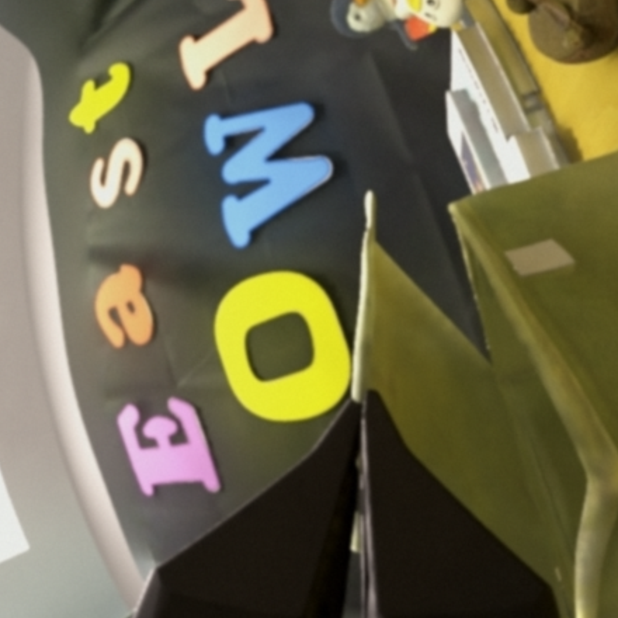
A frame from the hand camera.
measured distance the white book at (479, 62) to the surface at (489, 291) - 295 millimetres
real distance the surface at (548, 511) to the surface at (559, 489) - 22 millimetres
the white book at (479, 62) distance from lens - 417 millimetres
the surface at (548, 511) distance from viewpoint - 247 millimetres
depth reading for the surface at (520, 431) - 320 millimetres
